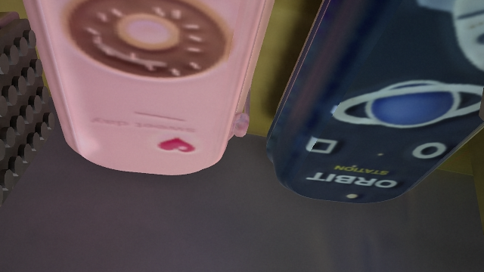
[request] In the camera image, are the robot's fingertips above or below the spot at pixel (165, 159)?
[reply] above
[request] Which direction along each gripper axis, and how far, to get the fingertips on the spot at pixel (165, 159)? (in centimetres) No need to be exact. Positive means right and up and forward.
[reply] (-4, -8, 10)
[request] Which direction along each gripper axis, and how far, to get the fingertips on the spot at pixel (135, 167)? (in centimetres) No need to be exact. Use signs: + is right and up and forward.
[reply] (-5, -9, 10)
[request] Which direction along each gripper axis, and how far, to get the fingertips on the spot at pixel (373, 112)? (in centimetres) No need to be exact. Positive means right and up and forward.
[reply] (4, -5, 7)
